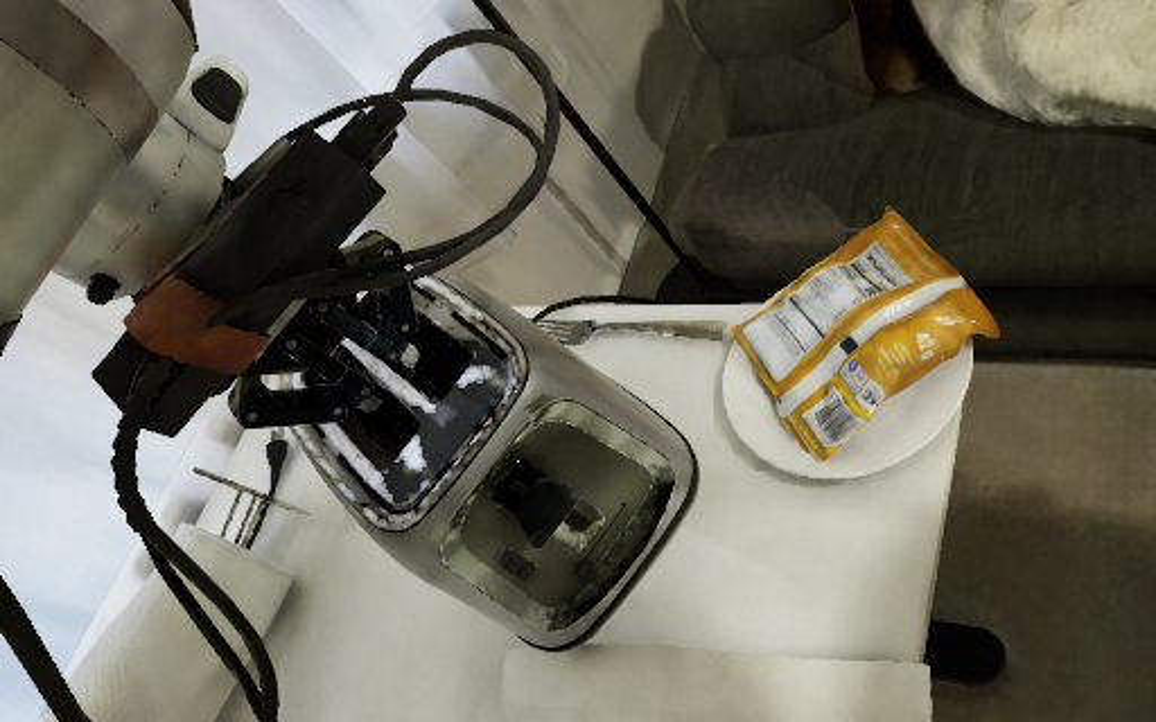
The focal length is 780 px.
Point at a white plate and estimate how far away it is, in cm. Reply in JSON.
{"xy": [906, 432], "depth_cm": 51.0}
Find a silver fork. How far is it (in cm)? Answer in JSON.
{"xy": [692, 328], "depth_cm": 65.4}
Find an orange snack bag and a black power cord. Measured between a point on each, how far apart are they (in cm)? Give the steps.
Orange snack bag: at (917, 319), depth: about 50.4 cm
Black power cord: at (276, 459), depth: about 87.1 cm
Offset across the image: about 57.2 cm
Depth offset = 87.1 - 50.4 = 36.7 cm
Straight-line distance = sqrt(offset across the image^2 + depth offset^2) = sqrt(57.2^2 + 36.7^2) = 68.0 cm
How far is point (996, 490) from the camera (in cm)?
117.5
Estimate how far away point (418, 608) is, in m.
0.67
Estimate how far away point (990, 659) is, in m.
1.05
